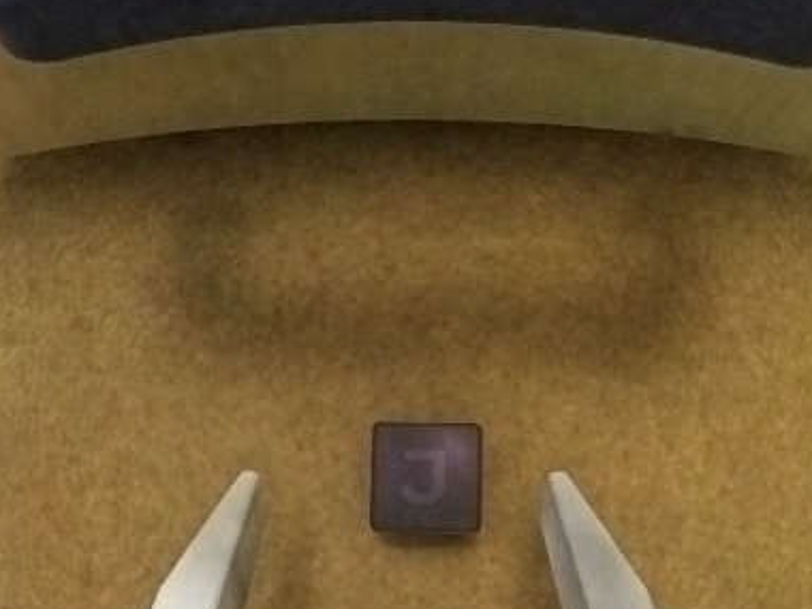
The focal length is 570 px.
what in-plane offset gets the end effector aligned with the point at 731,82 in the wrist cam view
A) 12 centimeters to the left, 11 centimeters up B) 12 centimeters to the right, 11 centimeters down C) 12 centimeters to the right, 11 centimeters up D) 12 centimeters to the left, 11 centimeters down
C
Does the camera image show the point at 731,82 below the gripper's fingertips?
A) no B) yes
A
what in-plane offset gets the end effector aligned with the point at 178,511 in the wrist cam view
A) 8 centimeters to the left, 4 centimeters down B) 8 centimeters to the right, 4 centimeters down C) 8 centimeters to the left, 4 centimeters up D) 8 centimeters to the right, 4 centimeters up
A
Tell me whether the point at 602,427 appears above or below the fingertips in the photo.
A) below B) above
B
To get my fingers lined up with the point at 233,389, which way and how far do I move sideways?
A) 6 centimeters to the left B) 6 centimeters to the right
A
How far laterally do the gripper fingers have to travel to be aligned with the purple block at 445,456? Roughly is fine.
1 centimeter to the right
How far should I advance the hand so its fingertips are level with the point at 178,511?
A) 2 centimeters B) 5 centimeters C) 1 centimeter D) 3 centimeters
D
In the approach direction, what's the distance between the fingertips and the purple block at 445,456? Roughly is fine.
2 centimeters
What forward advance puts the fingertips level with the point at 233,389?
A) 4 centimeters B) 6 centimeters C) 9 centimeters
B
